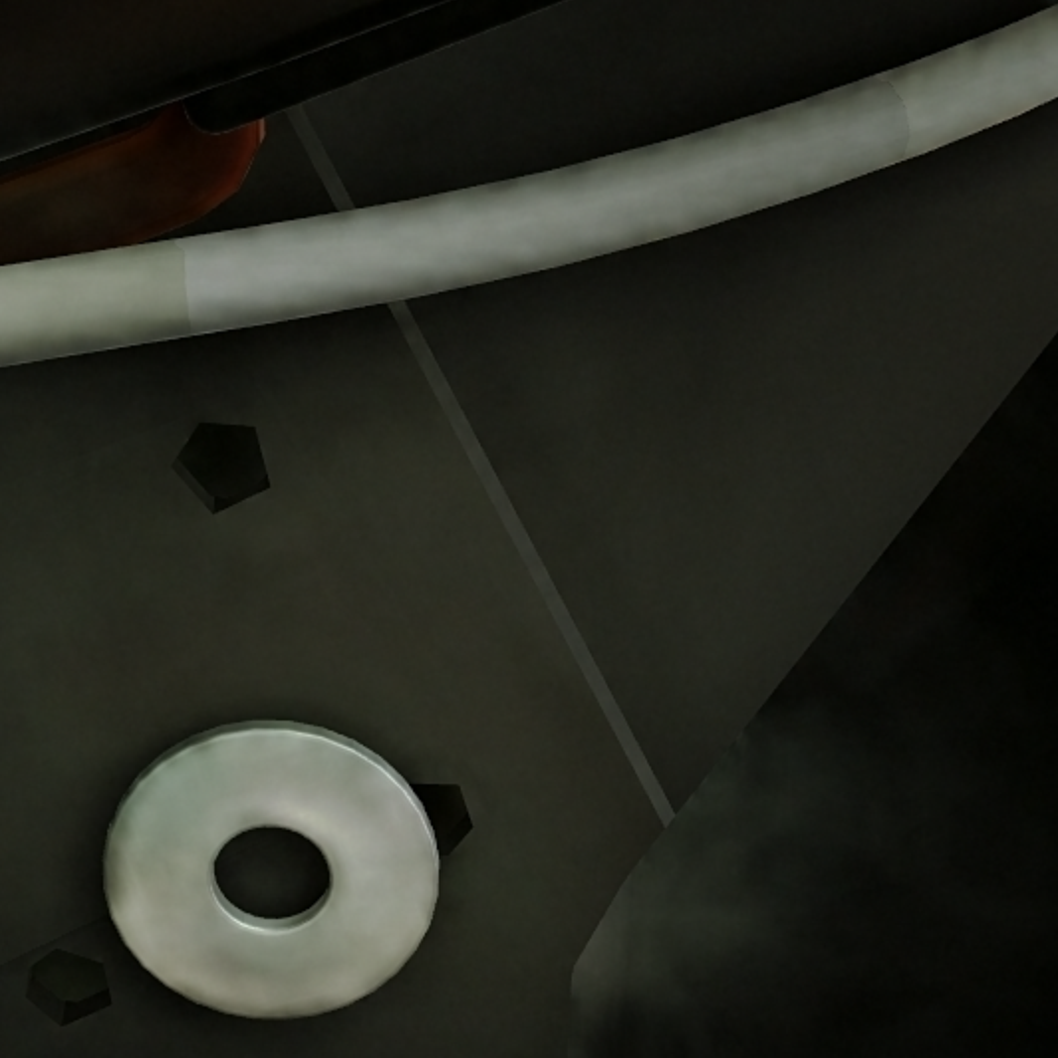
the washer at (370, 812) est. width (inches) = 0.8
